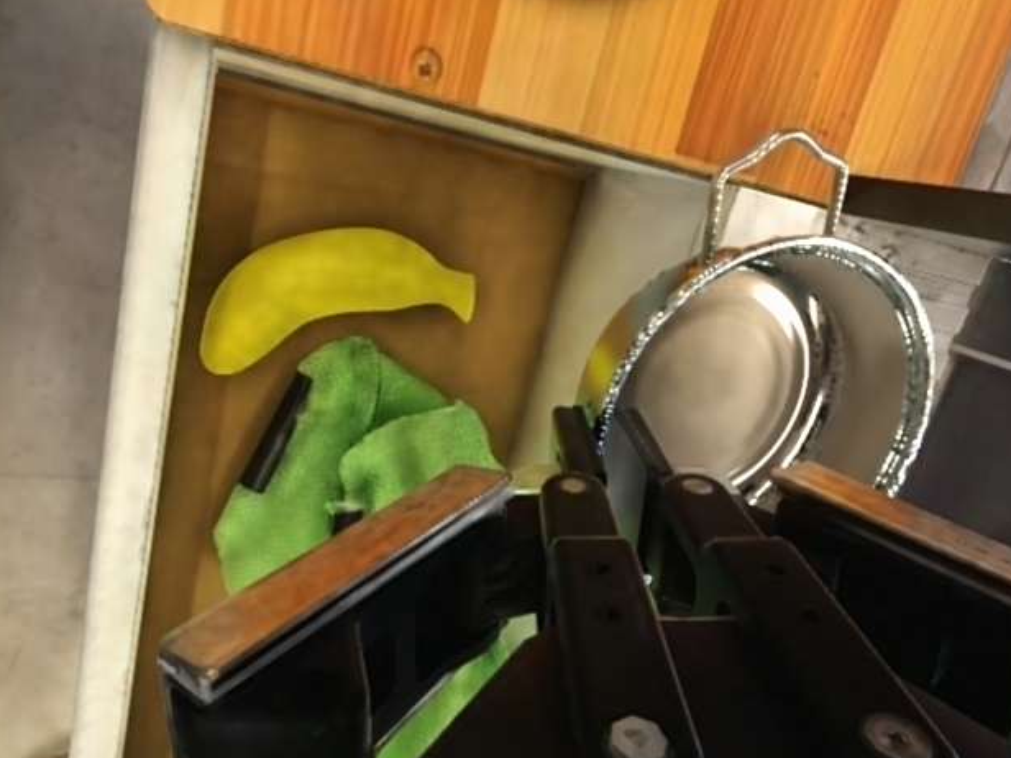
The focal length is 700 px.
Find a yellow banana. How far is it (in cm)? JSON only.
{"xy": [383, 279], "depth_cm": 24.1}
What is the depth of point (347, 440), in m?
0.283
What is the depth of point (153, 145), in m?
0.166
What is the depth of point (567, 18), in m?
0.175
